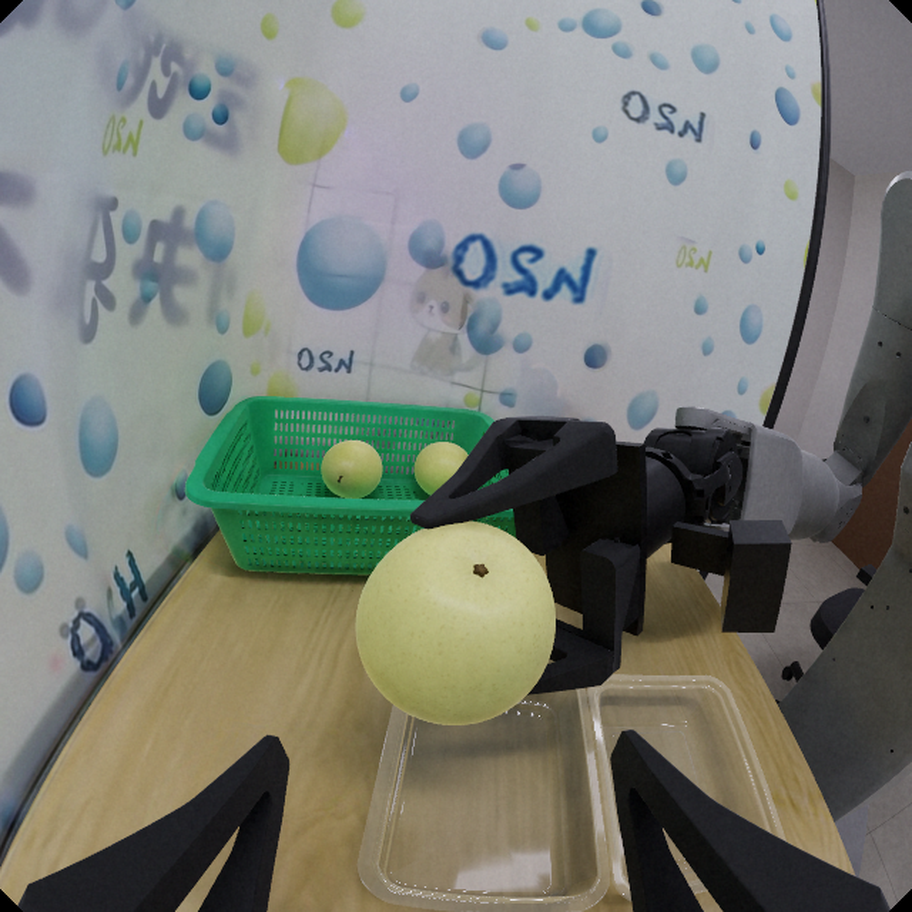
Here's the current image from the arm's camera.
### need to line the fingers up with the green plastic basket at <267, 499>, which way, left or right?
Left.

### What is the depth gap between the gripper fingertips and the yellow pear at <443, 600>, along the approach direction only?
Approximately 40 millimeters.

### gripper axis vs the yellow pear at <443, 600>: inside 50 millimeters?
Yep.

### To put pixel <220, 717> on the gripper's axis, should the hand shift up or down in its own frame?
Down.

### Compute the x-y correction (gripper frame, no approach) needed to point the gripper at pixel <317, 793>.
Left by 87 millimeters and down by 170 millimeters.

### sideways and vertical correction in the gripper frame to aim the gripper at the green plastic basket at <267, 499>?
Left by 148 millimeters and down by 34 millimeters.

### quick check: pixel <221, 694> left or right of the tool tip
Left.

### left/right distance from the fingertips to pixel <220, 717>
Left by 167 millimeters.

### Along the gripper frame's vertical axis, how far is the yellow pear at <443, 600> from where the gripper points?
Up by 22 millimeters.

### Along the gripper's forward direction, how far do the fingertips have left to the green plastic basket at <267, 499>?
Approximately 233 millimeters.

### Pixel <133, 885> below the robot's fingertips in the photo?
Yep.

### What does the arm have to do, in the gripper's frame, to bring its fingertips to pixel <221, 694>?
Left by 173 millimeters, down by 150 millimeters and forward by 126 millimeters.

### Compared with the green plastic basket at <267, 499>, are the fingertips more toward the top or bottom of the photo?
Bottom.

